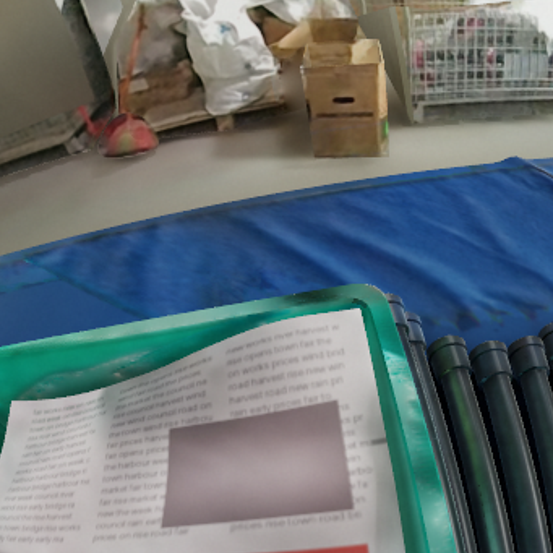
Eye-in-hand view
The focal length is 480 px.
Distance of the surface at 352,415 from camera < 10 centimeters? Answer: no
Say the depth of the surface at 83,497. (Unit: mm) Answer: 217
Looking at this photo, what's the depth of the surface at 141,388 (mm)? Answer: 265
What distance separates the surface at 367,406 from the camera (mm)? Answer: 221
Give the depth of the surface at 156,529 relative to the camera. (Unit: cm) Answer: 19
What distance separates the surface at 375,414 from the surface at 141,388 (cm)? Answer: 13
